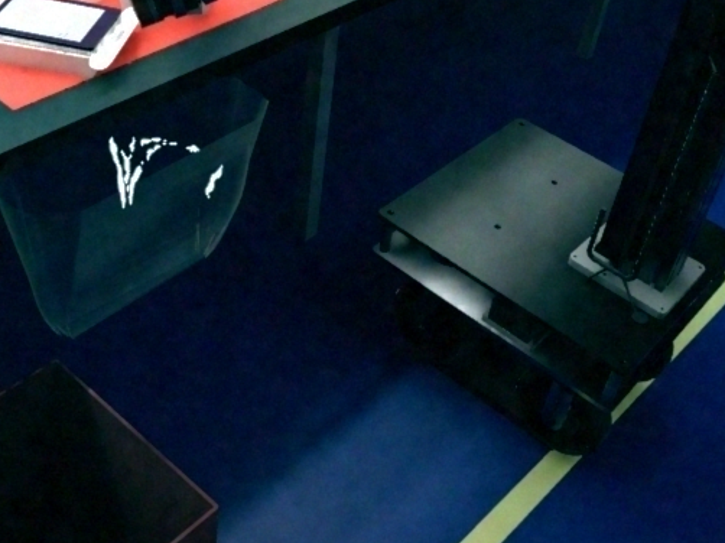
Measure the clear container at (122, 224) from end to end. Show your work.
Real span ≈ 33.6 cm
Edges: (20, 258), (252, 152)
Span in the image = √((252 - 20)² + (258 - 152)²) = 255 px
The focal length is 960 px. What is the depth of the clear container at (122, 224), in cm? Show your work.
Distance = focal length × real span / span in the image = 960 × 33.6 / 255 = 126.5 cm
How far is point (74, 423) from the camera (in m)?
1.415
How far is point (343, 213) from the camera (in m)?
2.308
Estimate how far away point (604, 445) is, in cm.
187.0
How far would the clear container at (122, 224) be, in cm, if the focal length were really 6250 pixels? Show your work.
Distance = focal length × real span / span in the image = 6250 × 33.6 / 255 = 823.5 cm
